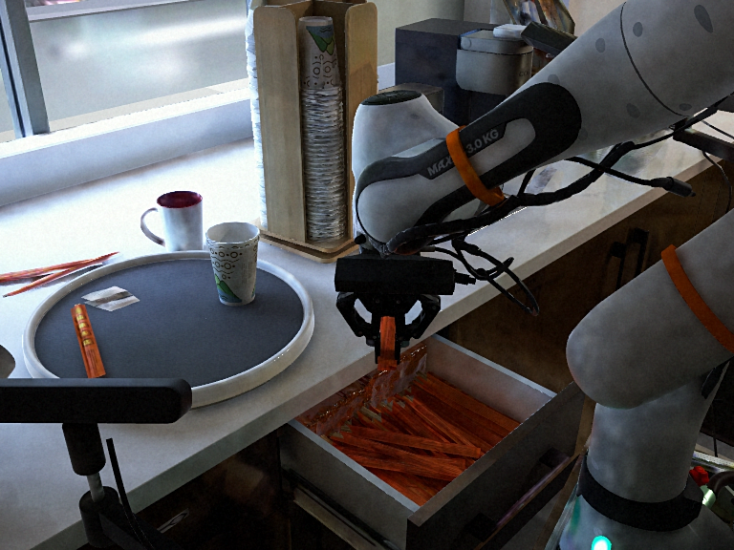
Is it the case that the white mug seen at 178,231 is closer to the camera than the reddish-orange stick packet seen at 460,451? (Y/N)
N.
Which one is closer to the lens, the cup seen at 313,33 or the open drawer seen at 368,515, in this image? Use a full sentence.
Comparing the cup seen at 313,33 with the open drawer seen at 368,515, the nearer to the camera is the open drawer.
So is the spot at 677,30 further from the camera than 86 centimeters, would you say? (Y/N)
N.
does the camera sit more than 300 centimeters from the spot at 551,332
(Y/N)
N.
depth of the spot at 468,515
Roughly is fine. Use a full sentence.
The scene depth at the spot at 468,515 is 104 centimeters.
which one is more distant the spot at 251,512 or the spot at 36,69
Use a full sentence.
Comparing how far the spot at 251,512 and the spot at 36,69 are from the camera, the farther is the spot at 36,69.
